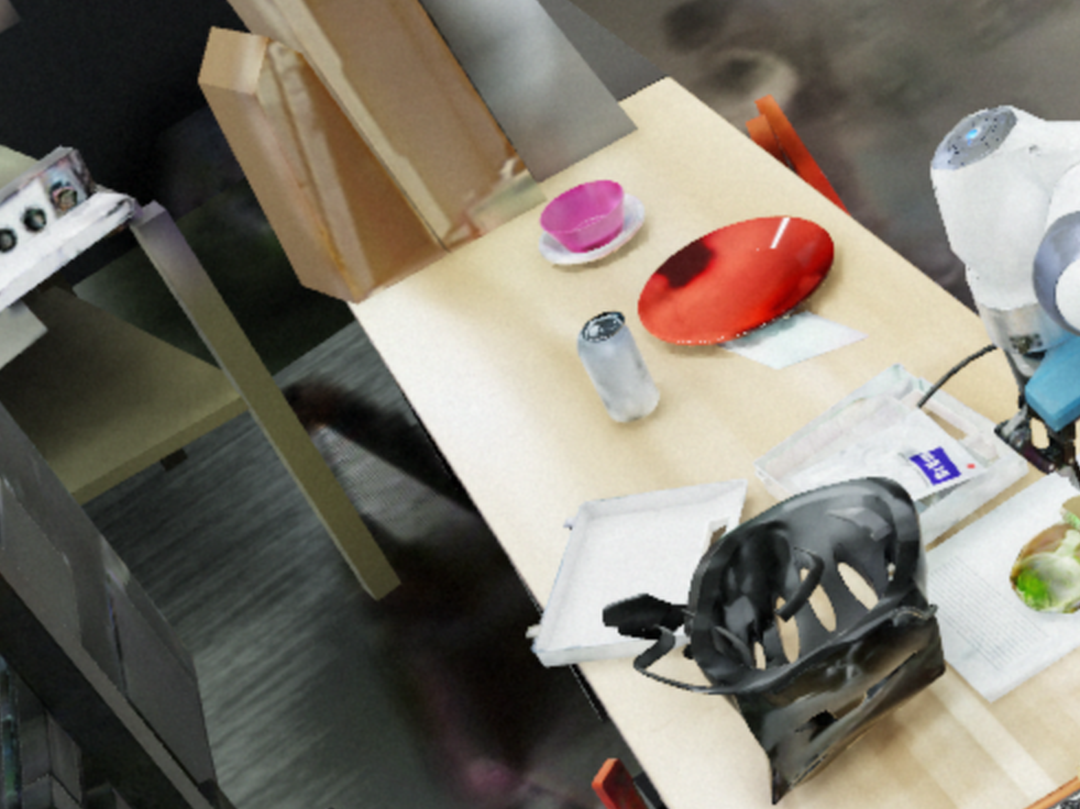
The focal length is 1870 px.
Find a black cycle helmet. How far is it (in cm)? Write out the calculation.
Position in the image: (841, 515)
Endpoints: (705, 694), (923, 545)
Apparent span = sqrt((923 - 705)**2 + (694 - 545)**2) = 264 px
True span ~ 23.0 cm
Depth = focal length * true span / apparent span = 1870 * 23.0 / 264 = 162.9 cm
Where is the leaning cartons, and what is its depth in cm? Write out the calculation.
Position in the image: (337, 179)
Endpoints: (208, 41), (388, 287)
Apparent span = sqrt((388 - 208)**2 + (287 - 41)**2) = 305 px
True span ~ 39.9 cm
Depth = focal length * true span / apparent span = 1870 * 39.9 / 305 = 244.6 cm
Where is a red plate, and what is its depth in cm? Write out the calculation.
Position in the image: (724, 295)
Endpoints: (642, 327), (829, 234)
Apparent span = sqrt((829 - 642)**2 + (327 - 234)**2) = 209 px
True span ~ 26.0 cm
Depth = focal length * true span / apparent span = 1870 * 26.0 / 209 = 232.6 cm
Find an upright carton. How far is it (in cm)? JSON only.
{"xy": [397, 108], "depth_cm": 252.8}
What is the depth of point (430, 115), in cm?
255.2
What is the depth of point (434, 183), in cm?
260.2
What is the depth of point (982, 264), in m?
1.396
